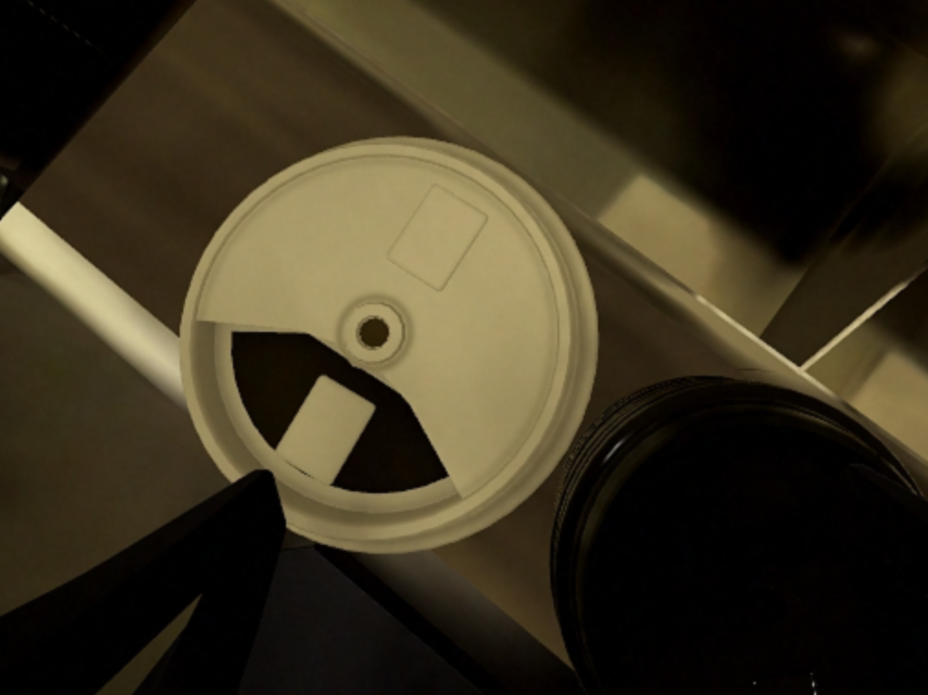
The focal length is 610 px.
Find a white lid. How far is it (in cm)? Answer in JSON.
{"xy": [503, 277], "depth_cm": 12.5}
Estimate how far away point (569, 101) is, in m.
0.216
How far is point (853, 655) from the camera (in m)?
0.130
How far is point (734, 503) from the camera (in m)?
0.145
